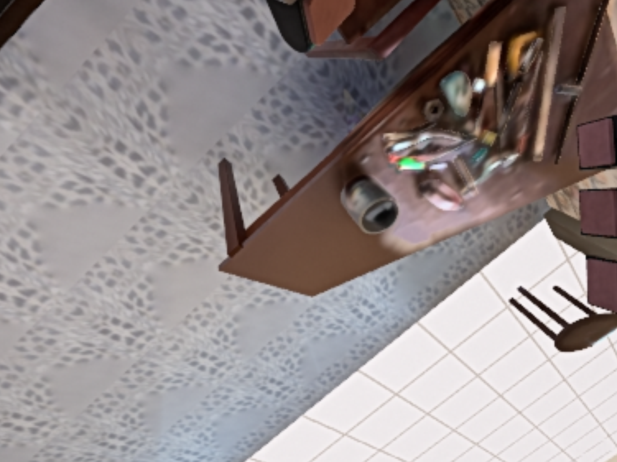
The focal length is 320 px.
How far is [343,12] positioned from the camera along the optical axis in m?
0.099

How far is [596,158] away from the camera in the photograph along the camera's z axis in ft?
0.578

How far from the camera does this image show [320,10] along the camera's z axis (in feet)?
0.294

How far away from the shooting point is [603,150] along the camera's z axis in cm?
17.2
